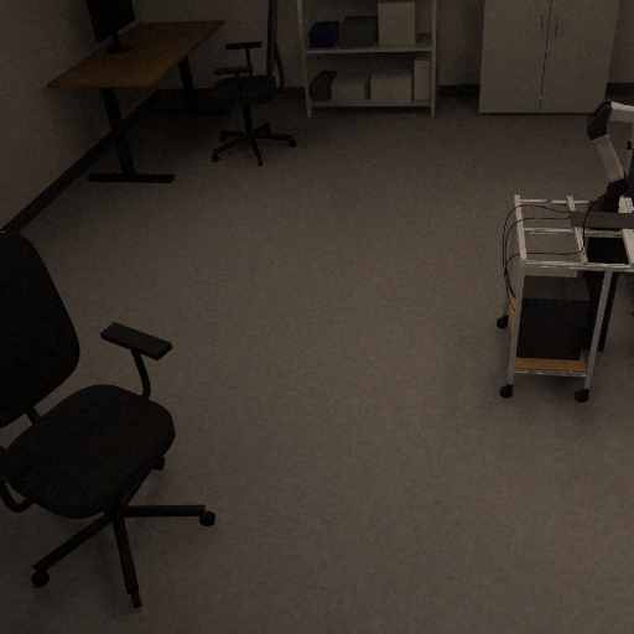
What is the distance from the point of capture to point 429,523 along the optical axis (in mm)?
2482

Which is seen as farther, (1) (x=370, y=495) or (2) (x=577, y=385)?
(2) (x=577, y=385)

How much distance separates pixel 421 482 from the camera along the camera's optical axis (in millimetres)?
2631

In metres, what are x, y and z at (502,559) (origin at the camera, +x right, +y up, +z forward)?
(0.617, -0.807, 2.344)

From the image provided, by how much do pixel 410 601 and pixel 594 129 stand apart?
1795 mm

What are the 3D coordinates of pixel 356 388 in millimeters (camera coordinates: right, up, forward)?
(171, -312, 3079)

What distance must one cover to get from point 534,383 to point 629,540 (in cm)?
80.9

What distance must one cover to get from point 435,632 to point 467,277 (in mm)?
1978

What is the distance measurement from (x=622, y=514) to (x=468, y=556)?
0.571 meters

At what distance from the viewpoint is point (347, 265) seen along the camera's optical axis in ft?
12.759

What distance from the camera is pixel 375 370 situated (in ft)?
10.369

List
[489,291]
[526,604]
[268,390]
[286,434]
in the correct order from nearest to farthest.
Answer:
[526,604]
[286,434]
[268,390]
[489,291]

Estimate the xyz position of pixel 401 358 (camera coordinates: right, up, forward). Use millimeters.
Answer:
(388, -190, 3214)

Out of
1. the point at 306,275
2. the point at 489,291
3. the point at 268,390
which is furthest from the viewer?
the point at 306,275

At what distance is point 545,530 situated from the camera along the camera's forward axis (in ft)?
7.934

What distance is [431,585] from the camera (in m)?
2.289

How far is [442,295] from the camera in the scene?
3587mm

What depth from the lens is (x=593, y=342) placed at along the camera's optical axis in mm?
2705

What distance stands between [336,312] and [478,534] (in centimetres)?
143.2

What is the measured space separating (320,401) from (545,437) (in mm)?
930

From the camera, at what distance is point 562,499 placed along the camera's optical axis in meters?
2.516

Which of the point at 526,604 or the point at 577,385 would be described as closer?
the point at 526,604

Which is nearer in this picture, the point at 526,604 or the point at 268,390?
the point at 526,604
